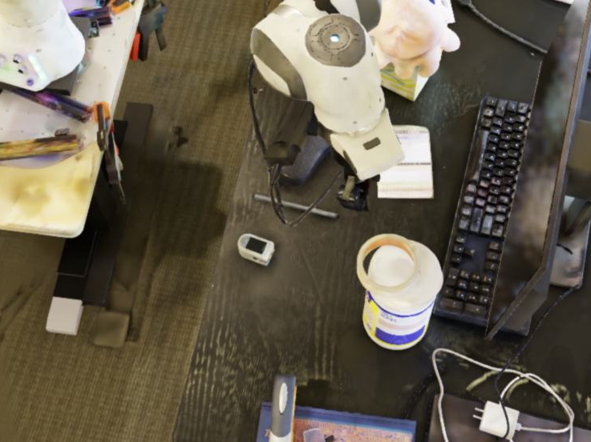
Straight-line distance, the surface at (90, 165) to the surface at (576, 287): 87 centimeters.
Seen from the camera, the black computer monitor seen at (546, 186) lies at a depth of 132 centimeters.
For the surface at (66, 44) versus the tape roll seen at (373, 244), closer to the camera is the tape roll seen at (373, 244).
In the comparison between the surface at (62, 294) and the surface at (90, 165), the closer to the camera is the surface at (90, 165).
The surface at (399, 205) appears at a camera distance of 170 centimeters.
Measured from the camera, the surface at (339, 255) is 166 centimeters away.
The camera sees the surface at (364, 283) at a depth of 139 centimeters.
